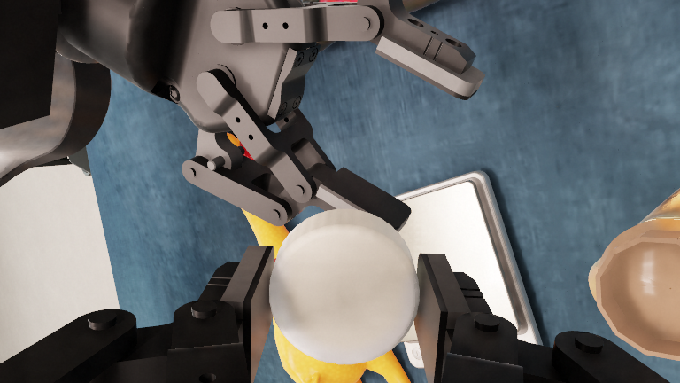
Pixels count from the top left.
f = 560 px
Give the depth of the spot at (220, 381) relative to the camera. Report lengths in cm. 8.2
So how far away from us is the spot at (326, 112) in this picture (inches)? 17.1
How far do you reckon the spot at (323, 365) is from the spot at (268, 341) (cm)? 14.0
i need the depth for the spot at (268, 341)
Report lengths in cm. 53.5
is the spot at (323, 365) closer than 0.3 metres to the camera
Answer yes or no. No.
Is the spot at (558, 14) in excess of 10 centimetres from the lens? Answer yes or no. Yes.
